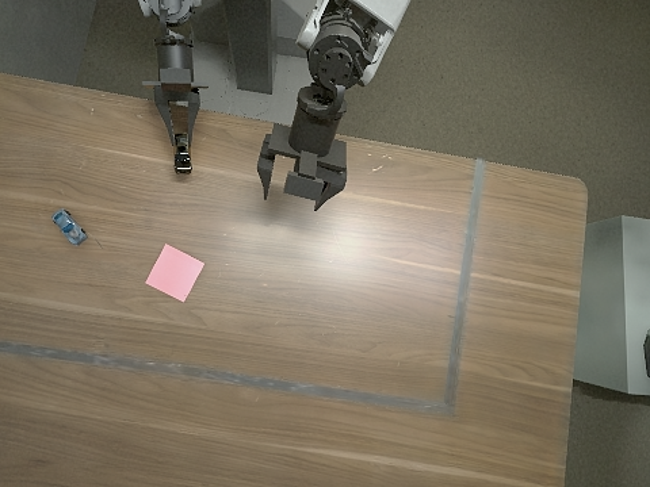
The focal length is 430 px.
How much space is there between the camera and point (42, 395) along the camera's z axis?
2.270ft

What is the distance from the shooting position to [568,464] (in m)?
1.661

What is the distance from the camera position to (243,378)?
73.3 cm

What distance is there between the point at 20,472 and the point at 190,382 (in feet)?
0.993

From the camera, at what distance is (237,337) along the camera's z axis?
0.741 meters

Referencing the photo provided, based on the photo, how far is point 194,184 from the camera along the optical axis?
0.768 meters

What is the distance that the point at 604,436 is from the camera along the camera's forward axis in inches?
66.58

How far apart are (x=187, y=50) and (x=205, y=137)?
15.5 cm

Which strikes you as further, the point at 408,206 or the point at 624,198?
the point at 624,198

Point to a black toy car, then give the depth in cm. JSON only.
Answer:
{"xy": [184, 157], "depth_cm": 72.2}

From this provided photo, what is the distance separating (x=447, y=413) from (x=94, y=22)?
6.174ft

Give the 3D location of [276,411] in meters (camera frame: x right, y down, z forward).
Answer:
(-0.083, 0.288, 0.733)

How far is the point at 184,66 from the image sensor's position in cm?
67.5

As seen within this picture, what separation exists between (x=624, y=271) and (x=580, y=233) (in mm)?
780

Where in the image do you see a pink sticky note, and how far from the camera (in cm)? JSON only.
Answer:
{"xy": [180, 267], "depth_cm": 74.4}

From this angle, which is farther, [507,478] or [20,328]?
[507,478]

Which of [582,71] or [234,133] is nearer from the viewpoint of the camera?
[234,133]

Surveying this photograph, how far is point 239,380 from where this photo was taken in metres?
0.732

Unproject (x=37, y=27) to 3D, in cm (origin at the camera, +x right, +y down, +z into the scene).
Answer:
(-94.2, -70.7, 135.4)
